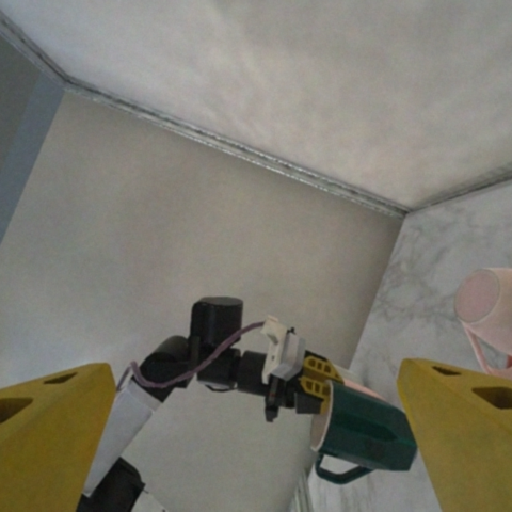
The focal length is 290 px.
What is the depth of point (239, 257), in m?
0.784
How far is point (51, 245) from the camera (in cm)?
77.7
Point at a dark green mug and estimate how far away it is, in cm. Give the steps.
Location: (373, 419)
Edge pixels: (345, 484), (378, 397)
Size in pixels = √((378 − 345)² + (484 − 397)²) = 93 px
Physical size ≈ 11.4 cm
Distance = focal length × physical size / size in pixels = 290 × 11.4 / 93 = 35.5 cm
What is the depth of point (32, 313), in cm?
77.0
